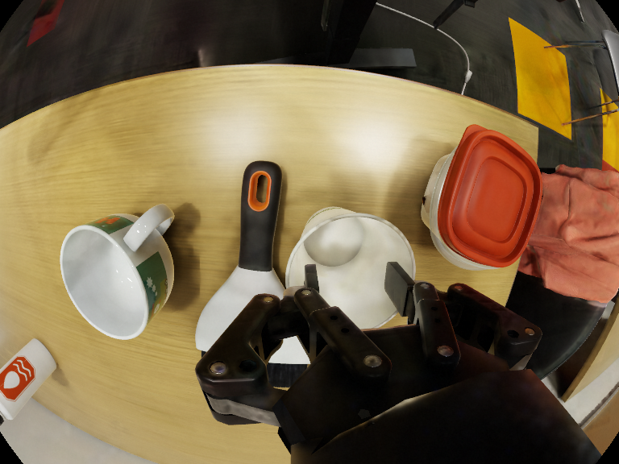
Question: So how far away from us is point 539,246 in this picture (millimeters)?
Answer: 357 mm

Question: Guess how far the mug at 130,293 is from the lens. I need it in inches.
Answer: 10 in

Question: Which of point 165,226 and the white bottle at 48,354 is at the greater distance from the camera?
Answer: the white bottle at 48,354

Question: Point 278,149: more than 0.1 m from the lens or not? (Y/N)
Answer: Y

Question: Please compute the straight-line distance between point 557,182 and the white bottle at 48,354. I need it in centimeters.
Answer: 115 cm

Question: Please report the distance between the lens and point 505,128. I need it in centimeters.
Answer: 23 cm

